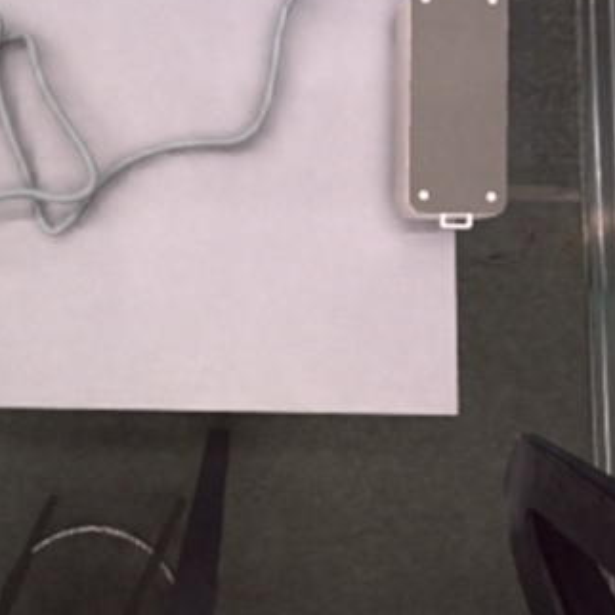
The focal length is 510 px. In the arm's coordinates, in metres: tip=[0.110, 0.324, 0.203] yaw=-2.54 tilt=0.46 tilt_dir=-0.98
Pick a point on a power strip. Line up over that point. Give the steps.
Power strip: pixel (463, 184)
Where the gripper would land: (243, 323)
Offset right in the image ≈ 0.153 m
Offset up in the image ≈ 0.100 m
Image right, in the arm's axes = (cos(yaw), sin(yaw)) = (cos(-2.54), sin(-2.54)) = (-0.824, -0.566)
Image up, in the arm's axes = (-sin(yaw), cos(yaw)) = (0.566, -0.824)
Move = offset right * image right + offset up * image up = 0.153 * (-0.824, -0.566) + 0.100 * (0.566, -0.824) = (-0.069, -0.169) m
Goal = tip + move = (0.110, 0.324) + (-0.069, -0.169) = (0.041, 0.155) m
Length of the move = sqrt((-0.069)^2 + (-0.169)^2) = 0.183 m
Lined up before moving (within 0.02 m)? 0.183 >= 0.02, so no
